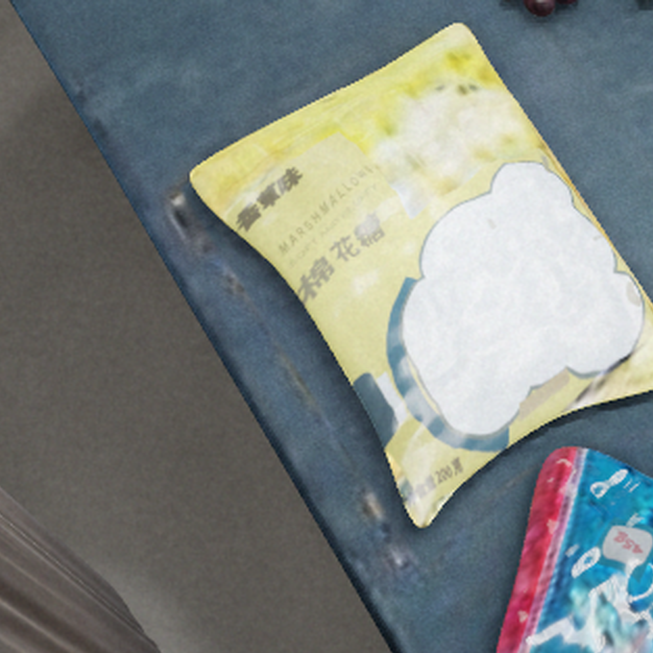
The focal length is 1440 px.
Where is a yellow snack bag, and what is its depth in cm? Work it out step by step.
Location: (487, 299)
Edges: (325, 96), (542, 425)
Span in the image = √((542 - 325)² + (425 - 96)²) = 394 px
Actual span ≈ 22.3 cm
Distance from the camera = focal length · actual span / span in the image = 1440 · 22.3 / 394 = 81.5 cm
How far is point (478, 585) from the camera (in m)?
0.740
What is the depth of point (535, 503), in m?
0.735
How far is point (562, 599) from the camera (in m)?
0.709
